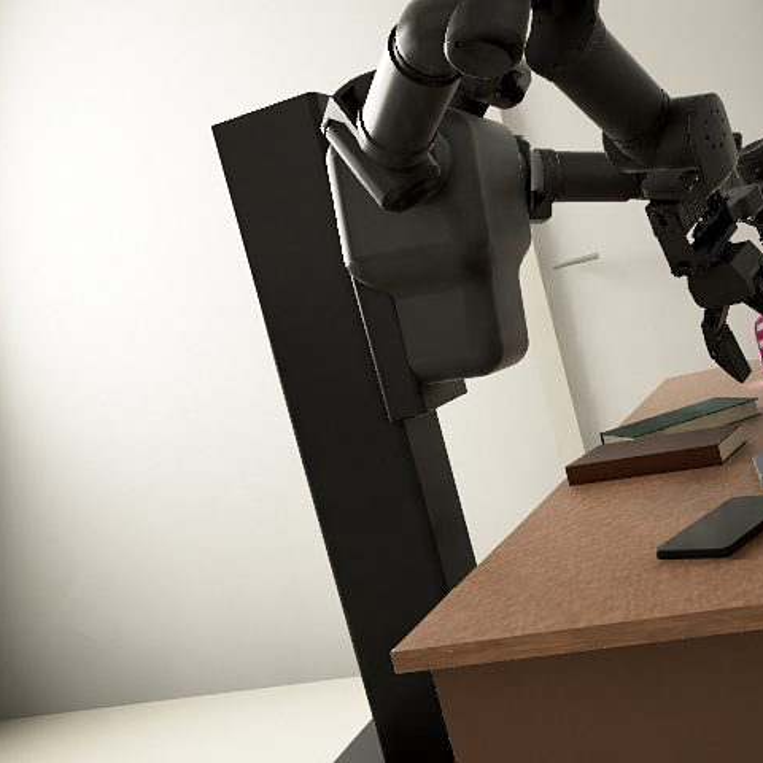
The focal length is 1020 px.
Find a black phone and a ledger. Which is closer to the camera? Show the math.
Black phone: pixel (747, 523), depth ≈ 85.9 cm
Ledger: pixel (612, 458), depth ≈ 121.3 cm
Comparison: 85.9 < 121.3
Answer: black phone
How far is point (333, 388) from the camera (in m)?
1.495
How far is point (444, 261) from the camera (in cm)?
136.3
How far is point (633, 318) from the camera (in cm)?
261.1
